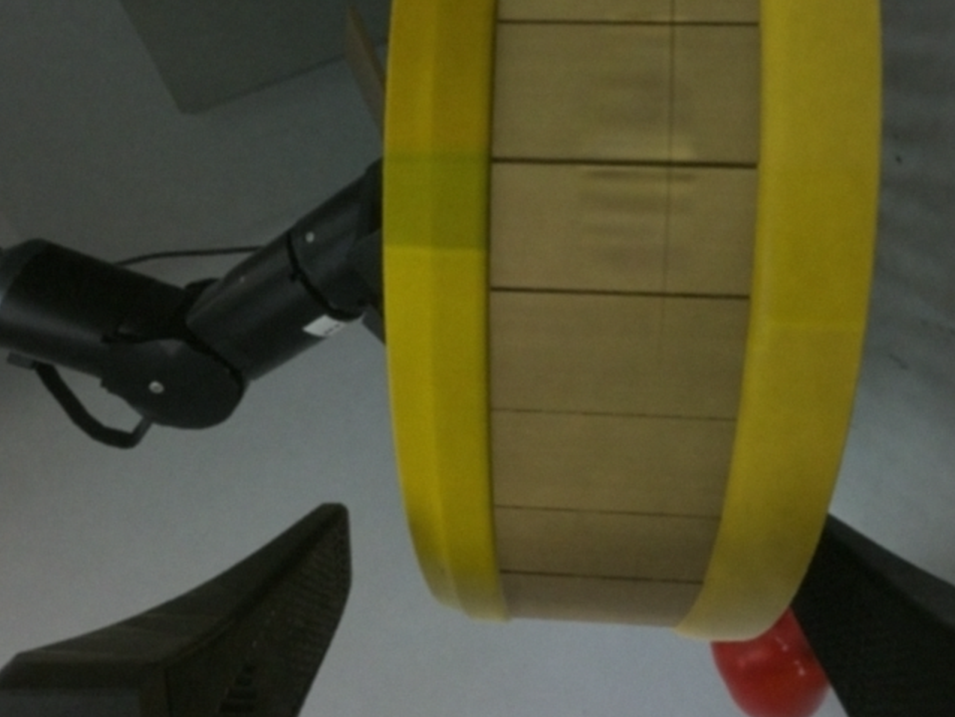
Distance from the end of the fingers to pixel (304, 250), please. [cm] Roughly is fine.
Something like 20 centimeters.
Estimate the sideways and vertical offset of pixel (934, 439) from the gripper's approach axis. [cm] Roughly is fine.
Move 13 centimeters right and 1 centimeter down.
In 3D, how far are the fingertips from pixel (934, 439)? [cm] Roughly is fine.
I'd put it at 16 centimeters.
